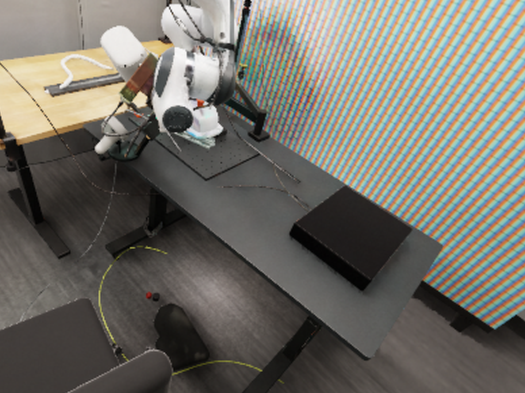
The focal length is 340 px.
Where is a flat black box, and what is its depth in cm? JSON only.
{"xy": [345, 246], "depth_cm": 100.7}
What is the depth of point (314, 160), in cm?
200.5
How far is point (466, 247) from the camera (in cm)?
164.6
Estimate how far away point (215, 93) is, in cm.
77.0
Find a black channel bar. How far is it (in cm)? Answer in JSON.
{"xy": [88, 84], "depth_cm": 149.2}
